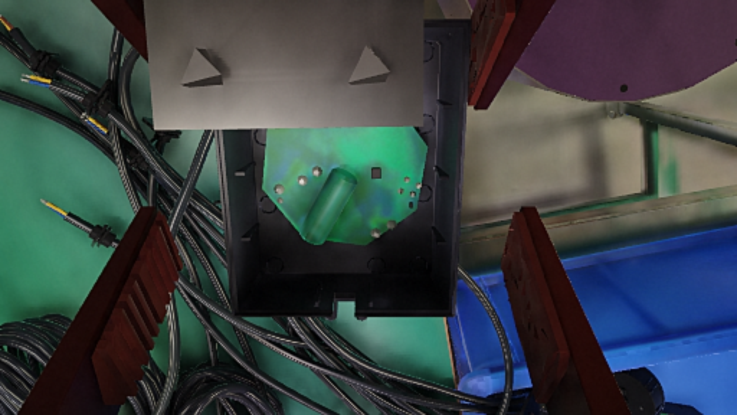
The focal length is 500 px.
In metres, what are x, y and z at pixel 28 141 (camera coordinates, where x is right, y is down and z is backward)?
(-0.212, -0.041, -0.310)

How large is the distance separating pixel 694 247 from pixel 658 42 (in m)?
0.411

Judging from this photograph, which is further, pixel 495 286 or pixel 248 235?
pixel 495 286

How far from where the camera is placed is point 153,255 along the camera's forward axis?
12.7 centimetres

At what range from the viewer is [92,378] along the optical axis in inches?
4.04

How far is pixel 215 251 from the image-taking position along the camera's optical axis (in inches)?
12.87

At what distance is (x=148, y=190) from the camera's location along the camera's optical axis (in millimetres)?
306

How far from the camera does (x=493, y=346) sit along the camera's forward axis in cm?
42.0

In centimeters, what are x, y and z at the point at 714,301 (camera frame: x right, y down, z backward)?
(28.5, 7.8, -41.1)

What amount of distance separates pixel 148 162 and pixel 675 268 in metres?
0.461

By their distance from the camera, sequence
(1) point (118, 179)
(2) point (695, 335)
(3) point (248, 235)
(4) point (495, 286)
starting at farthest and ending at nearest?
(4) point (495, 286)
(2) point (695, 335)
(1) point (118, 179)
(3) point (248, 235)

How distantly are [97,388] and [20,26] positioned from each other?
27.5 cm

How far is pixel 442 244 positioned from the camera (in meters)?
0.163

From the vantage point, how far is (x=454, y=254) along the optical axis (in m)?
0.156

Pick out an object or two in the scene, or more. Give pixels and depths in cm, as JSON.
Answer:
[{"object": "black cord", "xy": [497, 324], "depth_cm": 34.5}]

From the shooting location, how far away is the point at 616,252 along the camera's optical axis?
504 mm

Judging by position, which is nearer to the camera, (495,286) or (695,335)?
(695,335)

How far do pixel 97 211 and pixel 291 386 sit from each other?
182 mm
